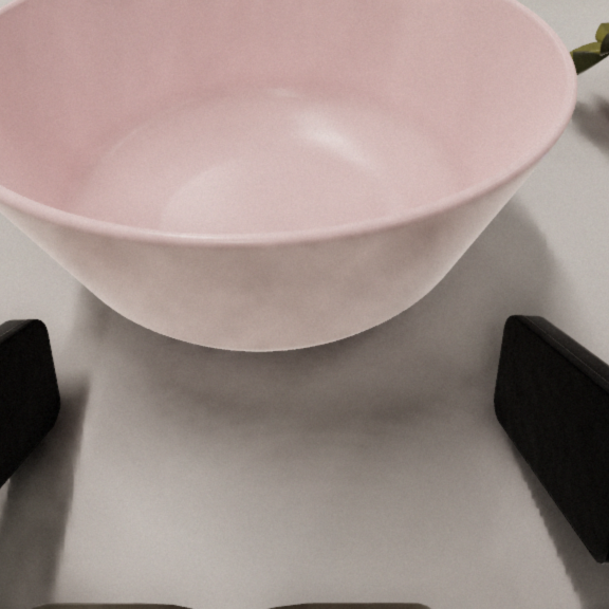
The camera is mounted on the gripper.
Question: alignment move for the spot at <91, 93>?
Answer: 5.0 cm to the left and 5.2 cm up

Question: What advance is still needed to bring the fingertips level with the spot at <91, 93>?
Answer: roughly 3.8 cm

